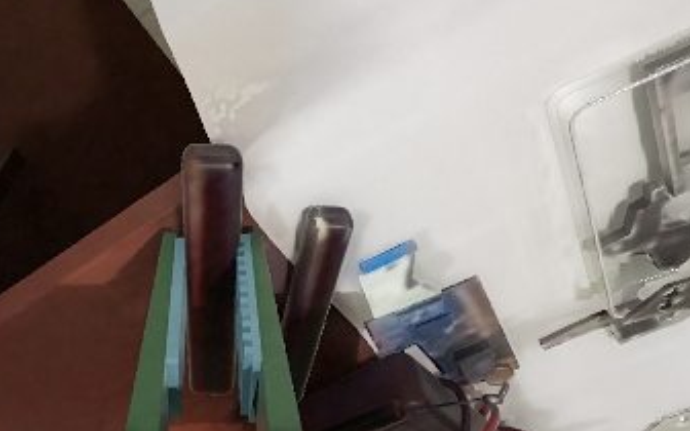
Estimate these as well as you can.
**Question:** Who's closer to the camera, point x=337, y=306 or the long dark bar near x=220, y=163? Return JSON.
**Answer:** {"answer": "long dark bar near x=220, y=163"}

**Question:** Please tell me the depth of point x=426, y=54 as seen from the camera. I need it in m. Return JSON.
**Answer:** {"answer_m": 0.141}

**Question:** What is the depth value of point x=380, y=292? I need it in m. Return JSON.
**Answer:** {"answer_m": 0.187}

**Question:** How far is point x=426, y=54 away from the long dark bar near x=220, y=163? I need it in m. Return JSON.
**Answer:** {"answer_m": 0.058}

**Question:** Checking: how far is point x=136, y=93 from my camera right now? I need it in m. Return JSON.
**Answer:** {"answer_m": 0.854}

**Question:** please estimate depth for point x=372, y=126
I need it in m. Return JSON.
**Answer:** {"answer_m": 0.150}

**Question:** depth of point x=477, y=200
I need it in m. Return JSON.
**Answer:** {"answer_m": 0.174}

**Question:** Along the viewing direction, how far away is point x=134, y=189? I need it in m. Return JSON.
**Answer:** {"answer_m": 0.964}

